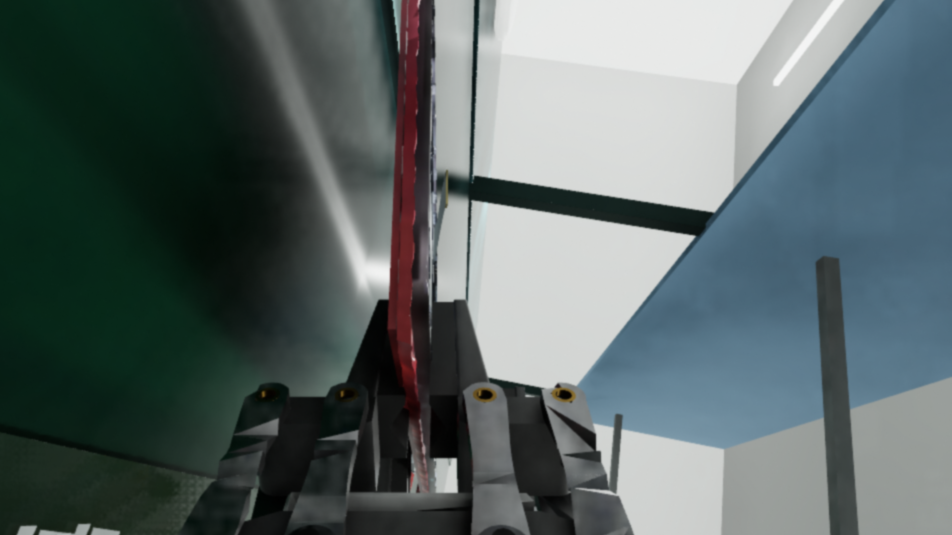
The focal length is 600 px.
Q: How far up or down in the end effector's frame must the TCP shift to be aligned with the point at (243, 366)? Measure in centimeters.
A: The TCP, moving up or down in the gripper's own frame to center on the point at (243, 366), needs to go 4.5 cm down.
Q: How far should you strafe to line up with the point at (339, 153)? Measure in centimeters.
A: The left-right offset of the point at (339, 153) with respect to the end effector is 5.4 cm to the left.
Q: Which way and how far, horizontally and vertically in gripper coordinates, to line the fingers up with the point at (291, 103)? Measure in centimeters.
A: In gripper coordinates, pointing the fingers straight at the point at (291, 103) calls for a shift of 6.2 cm to the left and 6.3 cm up.
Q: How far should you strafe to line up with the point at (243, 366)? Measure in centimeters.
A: The left-right offset of the point at (243, 366) with respect to the end effector is 8.3 cm to the left.
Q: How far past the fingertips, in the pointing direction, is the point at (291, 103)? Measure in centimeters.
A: For the fingertips to be even with the point at (291, 103), the arm must advance 9.8 cm.
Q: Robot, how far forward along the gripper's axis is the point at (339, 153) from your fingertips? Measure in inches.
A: Counting only the direction the gripper points, the point at (339, 153) is ahead of the jaw tips by 6.8 in.
